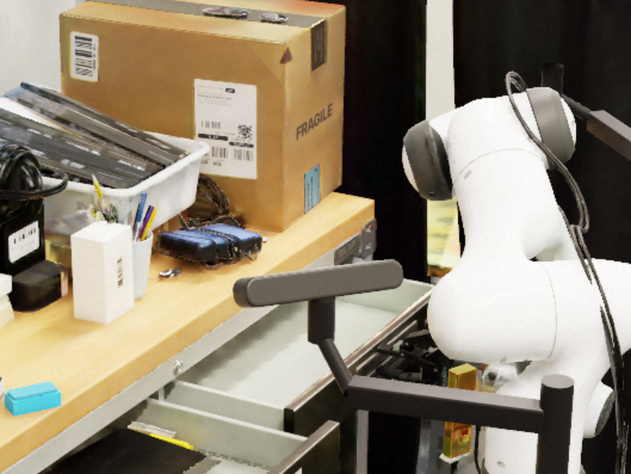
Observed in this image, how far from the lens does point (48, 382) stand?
8.052 ft

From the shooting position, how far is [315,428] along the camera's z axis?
8.818 ft

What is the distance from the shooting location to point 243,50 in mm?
2950

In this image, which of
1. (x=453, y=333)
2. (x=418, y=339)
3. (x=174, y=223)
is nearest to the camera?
(x=453, y=333)

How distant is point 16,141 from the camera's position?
2.859m

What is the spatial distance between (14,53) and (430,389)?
1.968 metres

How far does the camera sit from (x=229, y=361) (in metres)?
2.951

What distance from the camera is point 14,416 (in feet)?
7.929

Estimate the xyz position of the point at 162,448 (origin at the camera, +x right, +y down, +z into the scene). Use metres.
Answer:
(-0.208, 0.287, 2.614)

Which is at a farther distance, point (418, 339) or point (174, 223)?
point (174, 223)

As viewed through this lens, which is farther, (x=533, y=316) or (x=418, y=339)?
(x=418, y=339)

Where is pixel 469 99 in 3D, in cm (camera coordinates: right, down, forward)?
(26.4, -23.6, 329.2)

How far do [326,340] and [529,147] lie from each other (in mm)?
454

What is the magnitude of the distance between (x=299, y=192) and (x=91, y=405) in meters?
0.687

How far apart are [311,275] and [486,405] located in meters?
0.216

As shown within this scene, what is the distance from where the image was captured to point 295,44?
296.0cm

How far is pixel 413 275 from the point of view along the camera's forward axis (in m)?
3.539
